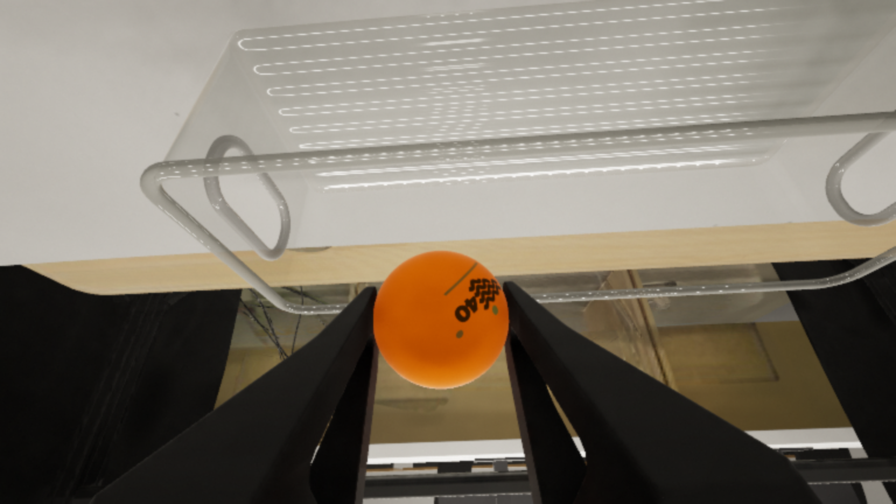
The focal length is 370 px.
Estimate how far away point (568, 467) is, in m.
0.089
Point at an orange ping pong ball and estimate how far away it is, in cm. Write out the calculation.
Position in the image: (448, 335)
Endpoints: (441, 251), (441, 388)
Apparent span = 388 - 251 = 137 px
Actual span ~ 3.7 cm
Depth = focal length * actual span / apparent span = 370 * 3.7 / 137 = 10.0 cm
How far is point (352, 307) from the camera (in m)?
0.095
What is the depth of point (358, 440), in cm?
9.1
